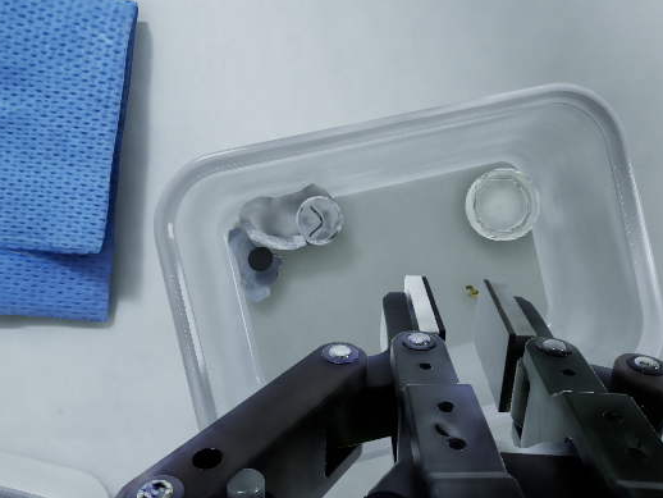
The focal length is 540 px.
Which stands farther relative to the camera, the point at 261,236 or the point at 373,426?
the point at 261,236

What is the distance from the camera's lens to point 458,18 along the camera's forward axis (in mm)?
246

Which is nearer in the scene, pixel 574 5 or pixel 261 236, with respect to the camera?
pixel 261 236

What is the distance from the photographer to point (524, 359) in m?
0.120

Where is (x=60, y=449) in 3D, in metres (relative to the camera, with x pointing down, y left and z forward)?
(0.085, 0.115, 0.231)

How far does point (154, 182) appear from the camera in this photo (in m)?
0.235

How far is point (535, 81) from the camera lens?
0.813 ft

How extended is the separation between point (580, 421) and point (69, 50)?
0.225 meters

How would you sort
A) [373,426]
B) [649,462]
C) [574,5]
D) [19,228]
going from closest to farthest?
[649,462] → [373,426] → [19,228] → [574,5]

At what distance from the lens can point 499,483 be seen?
7.0 cm

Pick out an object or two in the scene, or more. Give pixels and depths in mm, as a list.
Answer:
- round cap (501, 214): 242 mm
- crumpled scrap (318, 213): 225 mm

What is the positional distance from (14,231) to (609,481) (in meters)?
0.226

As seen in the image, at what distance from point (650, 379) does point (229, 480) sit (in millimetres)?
84

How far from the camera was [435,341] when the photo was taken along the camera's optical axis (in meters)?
0.118

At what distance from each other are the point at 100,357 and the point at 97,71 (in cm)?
11.9

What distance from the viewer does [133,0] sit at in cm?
23.5

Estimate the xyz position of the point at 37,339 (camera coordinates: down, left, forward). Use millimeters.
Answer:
(39, 124, 231)

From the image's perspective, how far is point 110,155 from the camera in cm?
21.7
